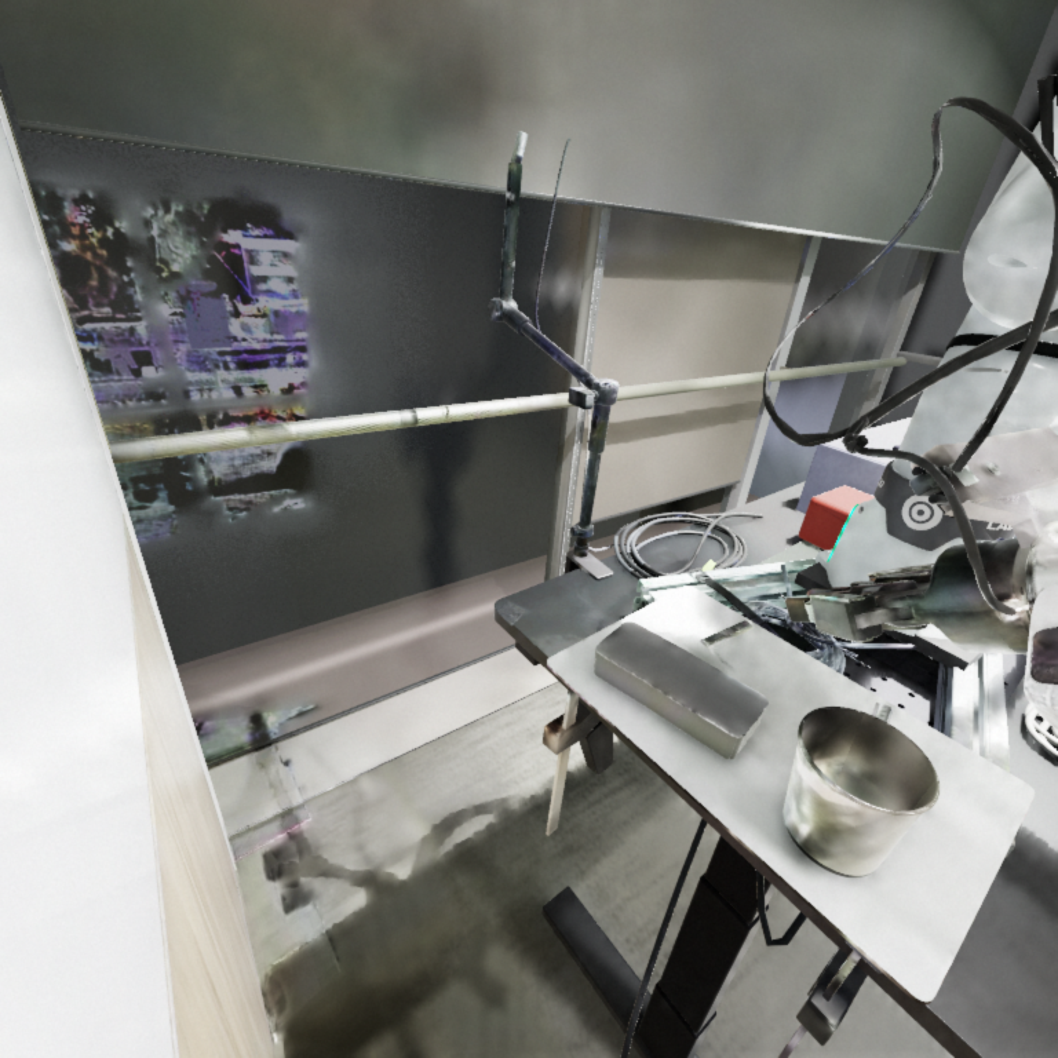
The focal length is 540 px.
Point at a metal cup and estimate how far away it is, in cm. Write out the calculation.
Pixel: (860, 756)
Opposite edges: (795, 843), (897, 729)
Apparent span = sqrt((897 - 795)**2 + (843 - 729)**2) = 153 px
True span ~ 9.3 cm
Depth = focal length * true span / apparent span = 540 * 9.3 / 153 = 32.8 cm
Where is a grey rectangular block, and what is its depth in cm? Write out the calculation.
Pixel: (733, 711)
Opposite edges: (605, 637), (753, 732)
Apparent span = sqrt((753 - 605)**2 + (732 - 637)**2) = 176 px
True span ~ 12.9 cm
Depth = focal length * true span / apparent span = 540 * 12.9 / 176 = 39.6 cm
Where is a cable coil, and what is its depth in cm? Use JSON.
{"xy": [667, 518], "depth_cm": 81.9}
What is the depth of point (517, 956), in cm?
109.1
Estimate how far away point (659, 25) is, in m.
1.09
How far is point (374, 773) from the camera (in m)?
1.44
